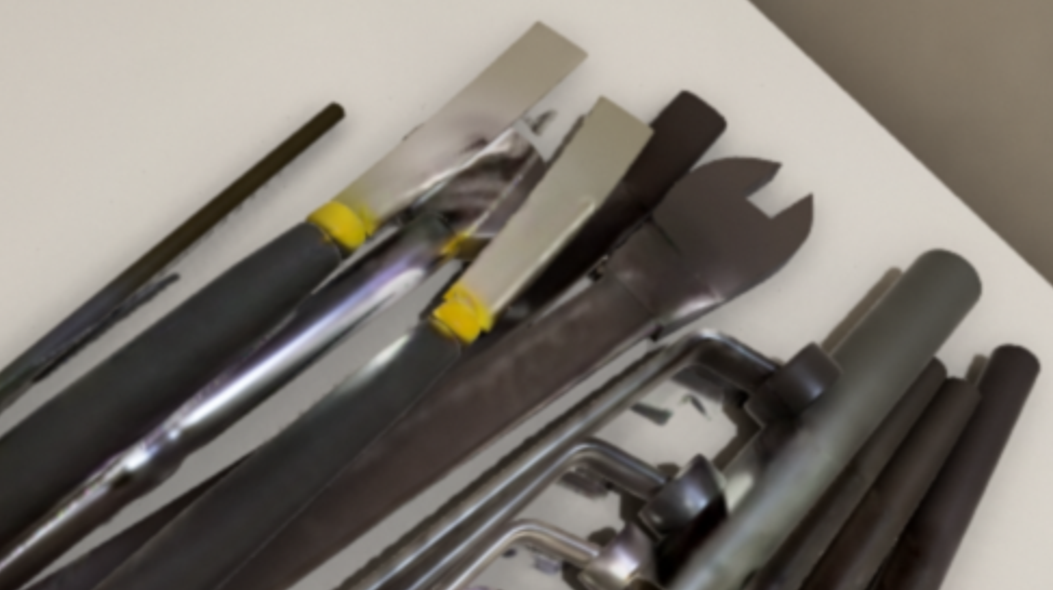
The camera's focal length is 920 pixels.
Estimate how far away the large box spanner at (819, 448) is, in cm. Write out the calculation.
Actual size: about 2.3 cm
Edges: (783, 419), (843, 467)
Size in the image = sqrt((843 - 783)^2 + (467 - 419)^2) = 77 px
Distance from the camera = focal length * actual size / size in the image = 920 * 2.3 / 77 = 27.5 cm
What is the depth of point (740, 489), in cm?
25.2
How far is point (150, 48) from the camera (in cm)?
28.9
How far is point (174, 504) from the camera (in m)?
0.222
